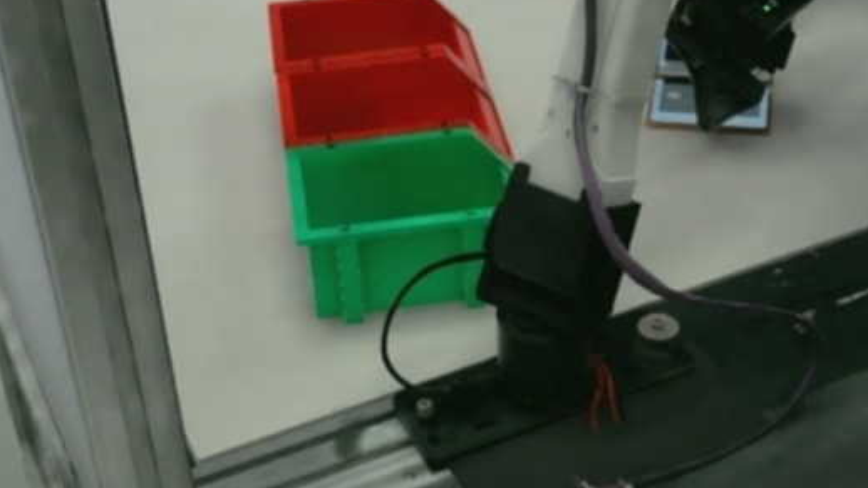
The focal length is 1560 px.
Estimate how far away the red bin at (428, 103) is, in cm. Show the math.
True size ~ 18.2 cm
Opposite edges: (278, 92), (497, 110)
Size in the image = sqrt((497 - 278)**2 + (110 - 92)**2) = 220 px
Depth = focal length * true size / size in the image = 1560 * 18.2 / 220 = 129.1 cm
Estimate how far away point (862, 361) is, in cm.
105.6
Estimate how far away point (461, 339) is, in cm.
109.9
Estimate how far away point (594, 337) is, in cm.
107.9
